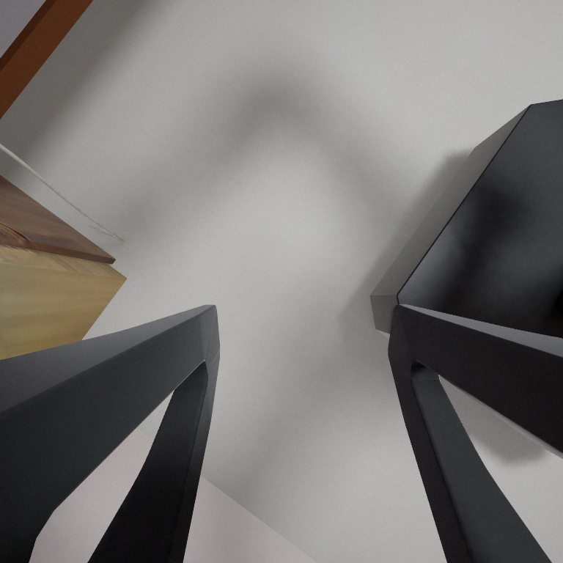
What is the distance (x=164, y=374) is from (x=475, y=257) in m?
0.770

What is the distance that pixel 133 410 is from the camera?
4.0cm

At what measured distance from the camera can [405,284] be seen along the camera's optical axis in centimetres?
69.9

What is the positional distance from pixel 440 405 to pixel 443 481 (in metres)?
0.013

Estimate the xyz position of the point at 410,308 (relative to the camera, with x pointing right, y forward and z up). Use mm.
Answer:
(27, 73, -6)

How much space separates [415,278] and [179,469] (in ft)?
2.298

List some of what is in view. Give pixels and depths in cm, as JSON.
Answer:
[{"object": "white cord", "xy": [42, 179], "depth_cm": 50.2}]

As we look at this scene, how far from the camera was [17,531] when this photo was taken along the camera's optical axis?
2.4 centimetres

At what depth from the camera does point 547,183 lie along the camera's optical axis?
0.710 meters

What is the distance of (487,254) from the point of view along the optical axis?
70.2 centimetres

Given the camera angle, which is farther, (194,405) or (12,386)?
(194,405)

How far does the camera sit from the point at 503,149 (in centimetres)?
71.3

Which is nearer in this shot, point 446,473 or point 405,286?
point 446,473

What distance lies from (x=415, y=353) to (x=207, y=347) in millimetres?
42

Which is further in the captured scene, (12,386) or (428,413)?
(428,413)

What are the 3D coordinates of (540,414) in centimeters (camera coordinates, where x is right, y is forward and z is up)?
(2.8, 3.8, -1.4)

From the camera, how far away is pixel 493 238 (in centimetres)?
70.4

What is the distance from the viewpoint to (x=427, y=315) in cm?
6.4
